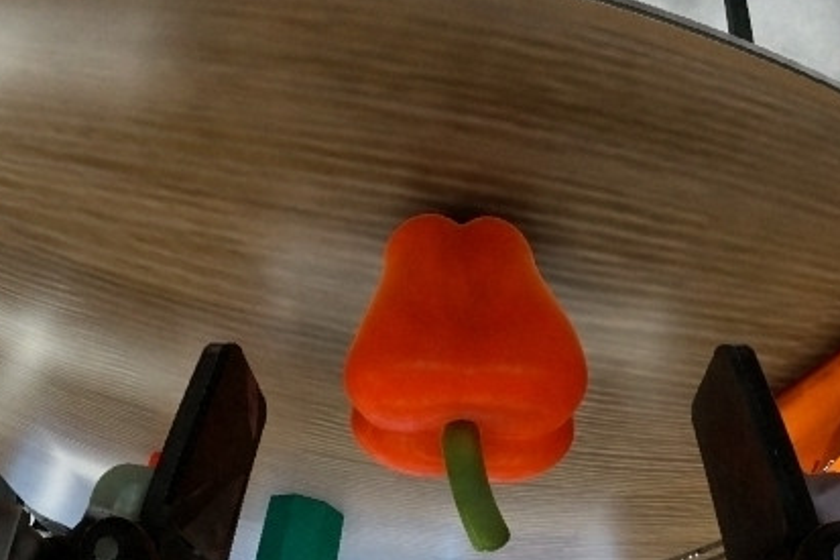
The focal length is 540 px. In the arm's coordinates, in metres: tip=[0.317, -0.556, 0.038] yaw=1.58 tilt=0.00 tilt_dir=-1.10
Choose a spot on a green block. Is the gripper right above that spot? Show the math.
Green block: pixel (289, 526)
Where the gripper would land: (480, 229)
Offset right in the picture ≈ -0.087 m
Offset up in the picture ≈ -0.152 m
Picture right, in the arm's axes = (cos(yaw), sin(yaw)) = (cos(1.58), sin(1.58)) = (-0.009, 1.000)
Picture up, in the arm's axes = (-sin(yaw), cos(yaw)) = (-1.000, -0.009)
Move = offset right × picture right + offset up × picture up = -0.087 × (-0.009, 1.000) + (-0.152) × (-1.000, -0.009) = (0.153, -0.086) m
New position = tip + move = (0.317, -0.556) + (0.153, -0.086) = (0.470, -0.642) m
Distance to move = √(0.153² + (-0.086)²) = 0.176 m
Lined up (within 0.02 m)? 0.176 ≥ 0.02, so no
